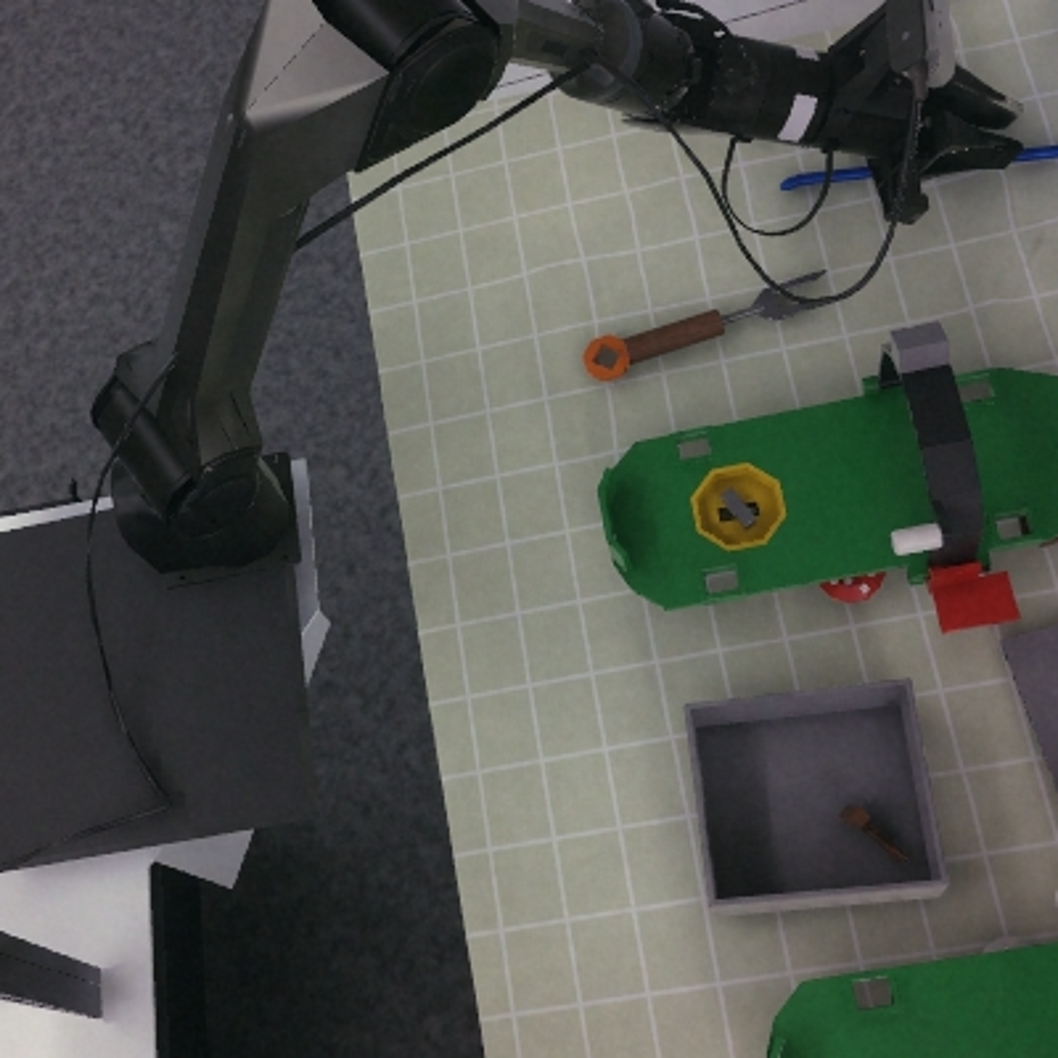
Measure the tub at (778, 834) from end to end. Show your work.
Real size ≈ 12.6 cm
Endpoints: (698, 814), (930, 785)
Size in the image = √((930 − 698)² + (814 − 785)²) = 234 px
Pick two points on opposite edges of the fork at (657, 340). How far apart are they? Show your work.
Real size ≈ 12.9 cm
Endpoints: (584, 365), (777, 301)
Size in the image = √((777 − 584)² + (365 − 301)²) = 203 px
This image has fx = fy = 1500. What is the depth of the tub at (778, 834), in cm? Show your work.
Depth = focal length × real size ÷ size in the image = 1500 × 12.6 ÷ 234 = 80.8 cm
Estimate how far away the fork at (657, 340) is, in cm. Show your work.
Depth = focal length × real size ÷ size in the image = 1500 × 12.9 ÷ 203 = 95.3 cm
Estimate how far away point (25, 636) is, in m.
0.993
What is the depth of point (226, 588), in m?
0.972
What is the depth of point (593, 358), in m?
0.977
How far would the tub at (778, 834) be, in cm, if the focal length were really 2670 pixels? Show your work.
Depth = focal length × real size ÷ size in the image = 2670 × 12.6 ÷ 234 = 143.8 cm
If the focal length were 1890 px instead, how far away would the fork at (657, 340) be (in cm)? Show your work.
Depth = focal length × real size ÷ size in the image = 1890 × 12.9 ÷ 203 = 120.1 cm
